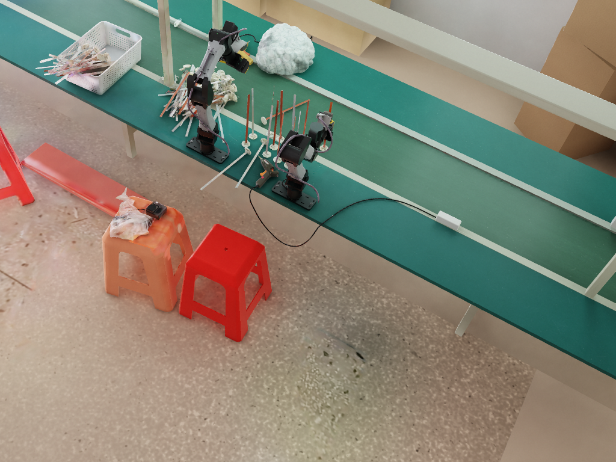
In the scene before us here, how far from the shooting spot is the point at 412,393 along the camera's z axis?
3152mm

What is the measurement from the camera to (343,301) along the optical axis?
342.6cm

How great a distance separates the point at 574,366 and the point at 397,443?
1.046 m

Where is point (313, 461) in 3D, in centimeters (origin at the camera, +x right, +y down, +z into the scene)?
(2.6, 103.4, 291.1)

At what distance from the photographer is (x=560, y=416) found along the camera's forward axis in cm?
315.7

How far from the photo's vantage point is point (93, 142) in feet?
12.882

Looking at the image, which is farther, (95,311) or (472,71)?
(95,311)

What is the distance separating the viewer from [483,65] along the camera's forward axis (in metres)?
2.018

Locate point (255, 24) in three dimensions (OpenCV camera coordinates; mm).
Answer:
(-288, -1142, 3591)

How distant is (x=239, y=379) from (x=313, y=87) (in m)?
1.501

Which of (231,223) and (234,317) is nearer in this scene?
(234,317)

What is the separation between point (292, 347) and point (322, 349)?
151 mm

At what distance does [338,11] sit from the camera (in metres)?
2.115

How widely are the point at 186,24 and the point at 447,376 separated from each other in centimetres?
230.8

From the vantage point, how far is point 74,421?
2.914 m

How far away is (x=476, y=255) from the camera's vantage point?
2.778 metres
